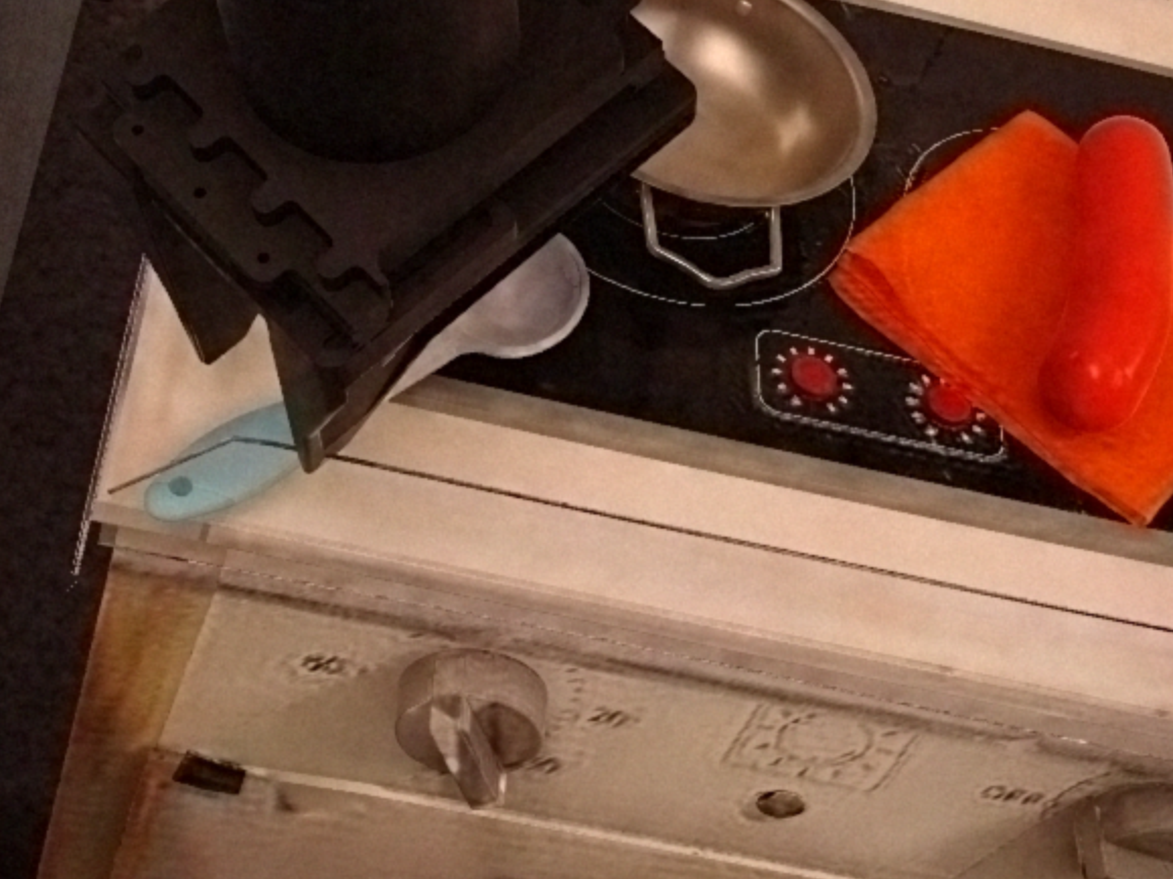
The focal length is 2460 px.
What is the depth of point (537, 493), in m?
0.60
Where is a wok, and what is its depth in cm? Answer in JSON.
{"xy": [744, 161], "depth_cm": 68.6}
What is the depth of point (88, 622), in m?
1.30
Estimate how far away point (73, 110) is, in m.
1.54
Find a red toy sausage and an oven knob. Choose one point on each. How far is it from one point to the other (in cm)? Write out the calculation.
Red toy sausage: at (1109, 260), depth ≈ 65.1 cm
Oven knob: at (501, 720), depth ≈ 61.3 cm
Gap across the image ≈ 19.8 cm
Depth gap = 65.1 - 61.3 = 3.8 cm
Straight-line distance = √(gap across the image² + depth gap²) = √(19.8² + 3.8²) = 20.2 cm
